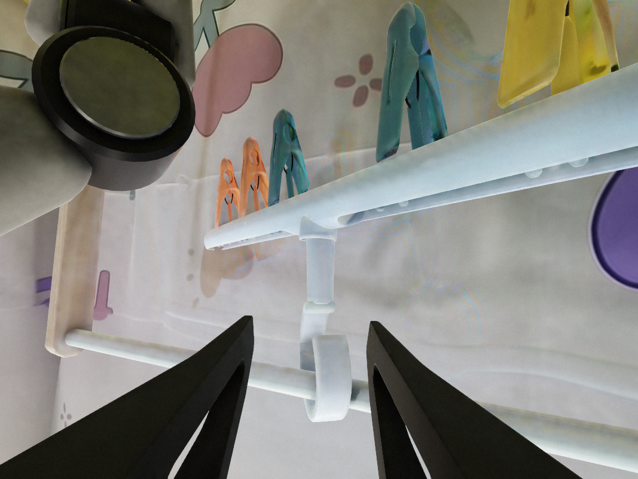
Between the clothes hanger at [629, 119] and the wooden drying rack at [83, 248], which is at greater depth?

Out of the clothes hanger at [629, 119] and the wooden drying rack at [83, 248], the one further from the camera is the wooden drying rack.

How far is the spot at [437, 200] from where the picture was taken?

Measured from the camera, the spot at [437, 200] is 119 millimetres away.

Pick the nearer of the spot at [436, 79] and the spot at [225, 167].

Between the spot at [436, 79] and the spot at [225, 167], the lens is nearest to the spot at [436, 79].

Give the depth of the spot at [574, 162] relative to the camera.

The camera sees the spot at [574, 162] at a depth of 78 millimetres.

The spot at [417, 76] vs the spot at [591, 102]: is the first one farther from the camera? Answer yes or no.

Yes

